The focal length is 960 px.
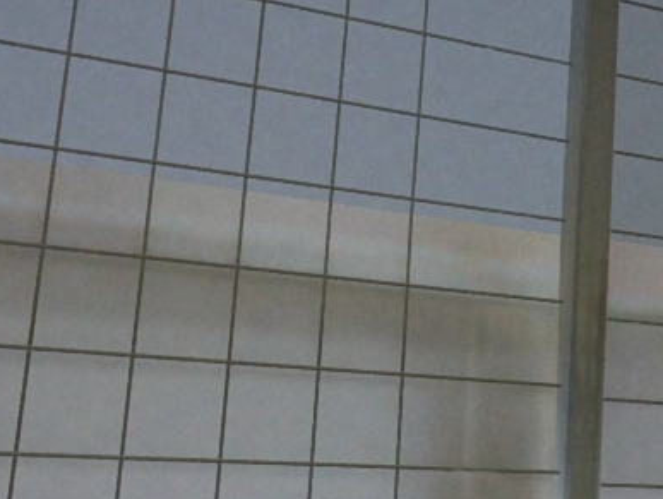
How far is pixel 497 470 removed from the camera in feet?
2.422

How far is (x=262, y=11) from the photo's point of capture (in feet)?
2.311

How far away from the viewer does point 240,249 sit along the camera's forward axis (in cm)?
68.6

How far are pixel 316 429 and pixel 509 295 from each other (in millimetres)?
188

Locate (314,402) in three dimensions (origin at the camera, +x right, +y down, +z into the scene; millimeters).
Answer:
(-12, 108, 695)

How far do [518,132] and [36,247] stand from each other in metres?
0.383

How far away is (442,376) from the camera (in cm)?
73.0

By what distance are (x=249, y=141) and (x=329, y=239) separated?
3.67 inches

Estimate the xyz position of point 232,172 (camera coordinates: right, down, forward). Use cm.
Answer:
(-7.1, -5.5, 68.6)

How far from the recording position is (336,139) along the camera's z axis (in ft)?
2.359

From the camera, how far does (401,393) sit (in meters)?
0.719

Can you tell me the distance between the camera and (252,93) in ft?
2.293

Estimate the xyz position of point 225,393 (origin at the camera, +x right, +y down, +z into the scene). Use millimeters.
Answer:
(-73, 99, 672)

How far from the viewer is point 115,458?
0.638 metres

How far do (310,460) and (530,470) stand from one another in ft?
0.586

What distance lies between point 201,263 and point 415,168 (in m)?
0.185

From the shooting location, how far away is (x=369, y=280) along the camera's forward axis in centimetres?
71.7

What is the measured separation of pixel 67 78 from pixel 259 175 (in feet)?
0.489
